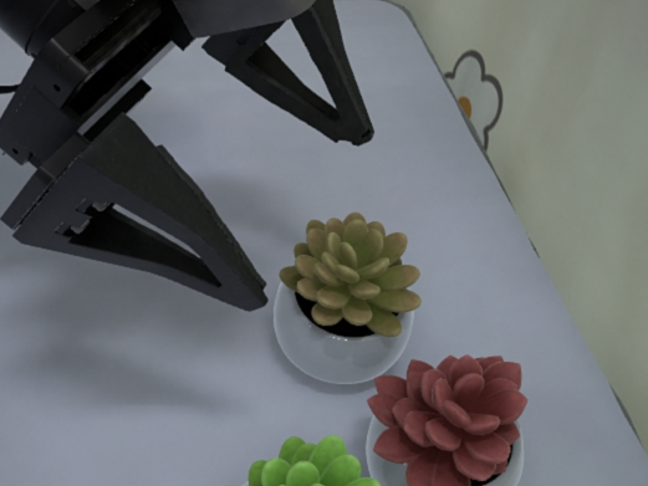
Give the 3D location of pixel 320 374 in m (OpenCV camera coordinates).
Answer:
(-0.002, 0.058, 0.327)

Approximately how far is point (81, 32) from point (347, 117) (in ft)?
0.398

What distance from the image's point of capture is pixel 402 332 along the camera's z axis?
325 mm

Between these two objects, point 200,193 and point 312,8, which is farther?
point 312,8

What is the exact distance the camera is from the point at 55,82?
213 millimetres

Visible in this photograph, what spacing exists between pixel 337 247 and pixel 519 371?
0.286 feet

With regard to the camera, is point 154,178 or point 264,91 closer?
point 154,178

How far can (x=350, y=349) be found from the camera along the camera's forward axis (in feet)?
1.030

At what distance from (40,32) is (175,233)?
77 mm

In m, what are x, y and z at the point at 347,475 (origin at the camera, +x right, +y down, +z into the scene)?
(0.008, 0.080, 0.254)

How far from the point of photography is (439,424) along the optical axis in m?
0.272

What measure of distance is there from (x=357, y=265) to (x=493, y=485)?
103 mm

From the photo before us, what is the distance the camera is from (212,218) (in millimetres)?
233

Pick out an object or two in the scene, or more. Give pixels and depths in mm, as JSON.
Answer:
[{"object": "red succulent", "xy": [462, 474], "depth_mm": 273}, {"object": "olive-yellow succulent", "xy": [338, 297], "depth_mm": 305}]

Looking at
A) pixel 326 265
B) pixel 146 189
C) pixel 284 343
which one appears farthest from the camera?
pixel 284 343

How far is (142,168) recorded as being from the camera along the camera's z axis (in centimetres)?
21.3

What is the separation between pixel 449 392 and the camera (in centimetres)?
27.4

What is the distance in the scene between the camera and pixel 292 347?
0.325 m
